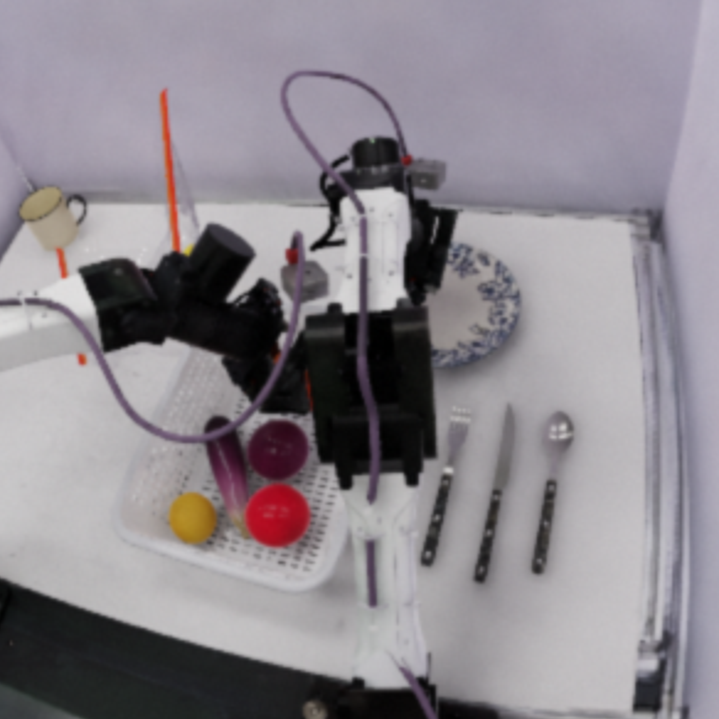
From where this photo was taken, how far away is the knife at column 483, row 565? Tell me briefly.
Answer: Roughly 68.1 cm from the viewpoint.
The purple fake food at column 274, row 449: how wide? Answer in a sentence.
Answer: I'd estimate 7.4 cm.
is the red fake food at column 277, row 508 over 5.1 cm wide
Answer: yes
